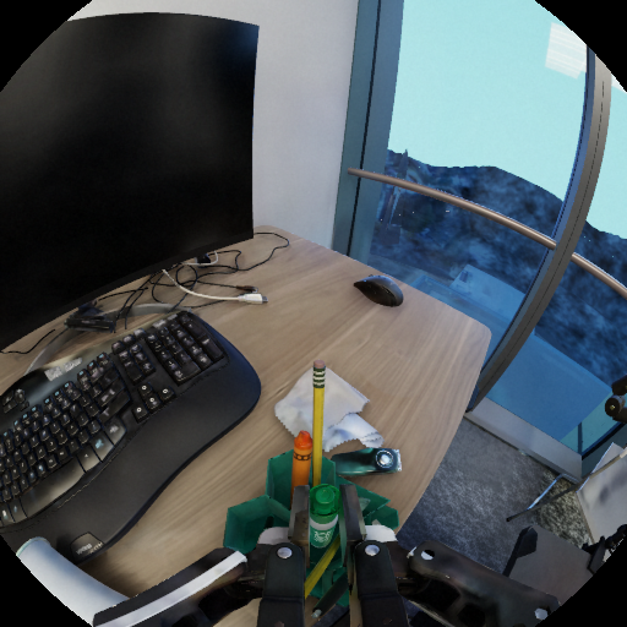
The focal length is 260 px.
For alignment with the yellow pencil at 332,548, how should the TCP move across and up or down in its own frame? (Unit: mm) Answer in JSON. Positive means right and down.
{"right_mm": 10, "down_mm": 101}
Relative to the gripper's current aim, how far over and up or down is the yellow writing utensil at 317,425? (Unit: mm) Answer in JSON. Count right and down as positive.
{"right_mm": -2, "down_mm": -8}
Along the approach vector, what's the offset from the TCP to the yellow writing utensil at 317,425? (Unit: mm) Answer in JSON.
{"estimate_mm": 65}
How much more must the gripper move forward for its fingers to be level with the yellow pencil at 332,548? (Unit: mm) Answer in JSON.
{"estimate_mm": 40}
